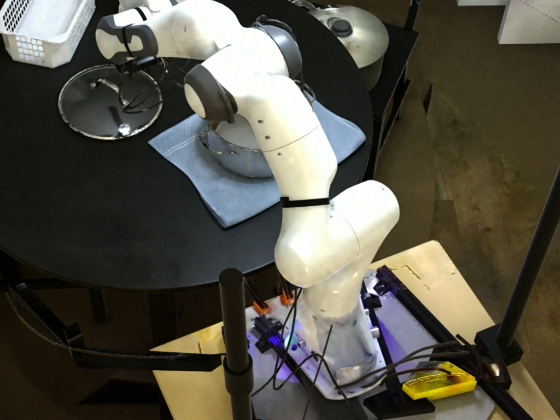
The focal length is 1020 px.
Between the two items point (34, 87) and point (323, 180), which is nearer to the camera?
point (323, 180)

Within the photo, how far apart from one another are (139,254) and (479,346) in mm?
758

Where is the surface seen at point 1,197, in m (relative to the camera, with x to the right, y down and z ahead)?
(-0.634, -0.029, 2.325)

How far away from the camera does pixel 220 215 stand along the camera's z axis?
2.30 metres

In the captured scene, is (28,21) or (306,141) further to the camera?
(28,21)

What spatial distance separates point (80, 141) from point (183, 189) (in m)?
0.29

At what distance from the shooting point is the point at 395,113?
3297mm

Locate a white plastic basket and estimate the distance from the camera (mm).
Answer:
(46,41), 2501 mm

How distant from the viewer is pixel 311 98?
2569 millimetres

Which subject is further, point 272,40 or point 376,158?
point 376,158

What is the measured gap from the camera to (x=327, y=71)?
263.2 cm

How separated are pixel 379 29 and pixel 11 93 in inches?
42.24

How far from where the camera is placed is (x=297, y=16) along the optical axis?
9.034 ft

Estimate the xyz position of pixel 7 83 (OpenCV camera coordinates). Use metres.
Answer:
(-0.678, -0.315, 2.541)

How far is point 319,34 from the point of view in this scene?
2.72 m

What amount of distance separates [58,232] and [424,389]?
88.1 cm

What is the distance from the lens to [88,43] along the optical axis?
2644mm

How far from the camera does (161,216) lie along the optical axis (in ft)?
7.61
